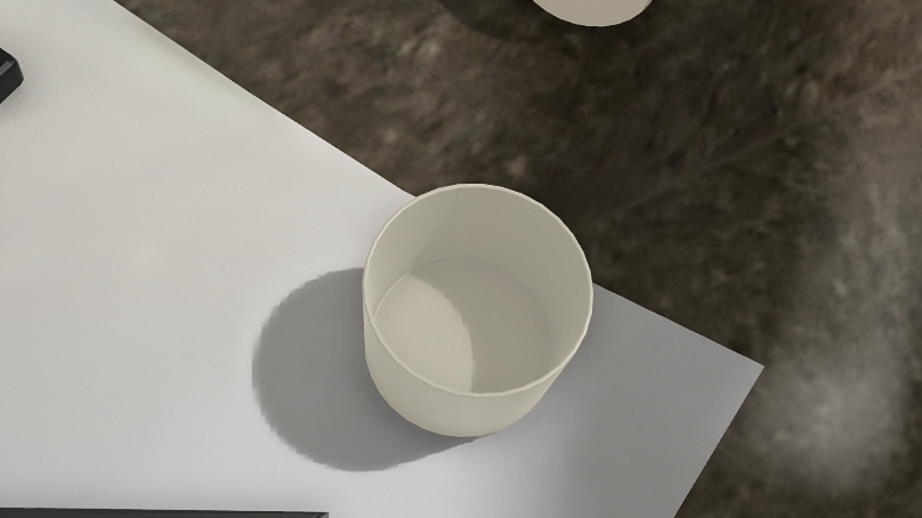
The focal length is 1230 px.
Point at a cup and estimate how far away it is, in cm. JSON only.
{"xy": [498, 308], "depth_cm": 32.5}
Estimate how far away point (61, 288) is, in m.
0.31
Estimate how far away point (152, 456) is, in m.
0.30
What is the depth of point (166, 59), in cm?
33.7
